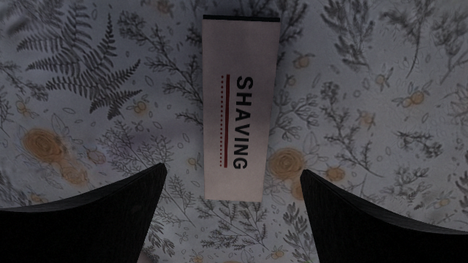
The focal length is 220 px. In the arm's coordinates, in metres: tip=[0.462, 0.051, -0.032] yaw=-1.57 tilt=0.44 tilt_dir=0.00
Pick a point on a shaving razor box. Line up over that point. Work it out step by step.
Shaving razor box: at (243, 46)
Where the gripper would land: (234, 132)
Gap right in the image ≈ 0.005 m
Gap up in the image ≈ 0.070 m
Image right, in the arm's axes = (cos(yaw), sin(yaw)) = (cos(-1.57), sin(-1.57)) = (0.001, -1.000)
Image up, in the arm's axes = (-sin(yaw), cos(yaw)) = (1.000, 0.001)
Move = gap right * image right + gap up * image up = 0.005 * (0.001, -1.000) + 0.070 * (1.000, 0.001) = (0.070, -0.005) m
Target = tip + move = (0.462, 0.051) + (0.070, -0.005) = (0.532, 0.046) m
Length of the move = sqrt(0.070^2 + (-0.005)^2) = 0.070 m
Lined up before the move (within 0.02 m)? 0.070 >= 0.02, so no
